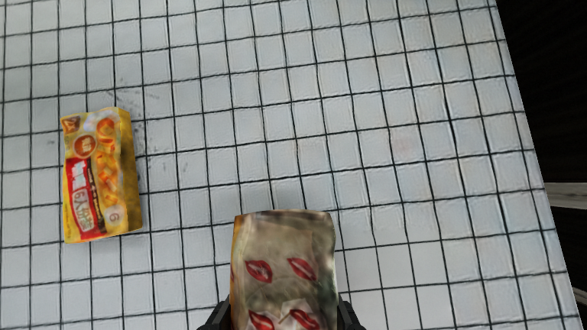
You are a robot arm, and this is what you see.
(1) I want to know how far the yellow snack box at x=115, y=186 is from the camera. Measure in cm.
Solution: 21.4 cm
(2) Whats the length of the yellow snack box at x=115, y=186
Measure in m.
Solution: 0.153 m
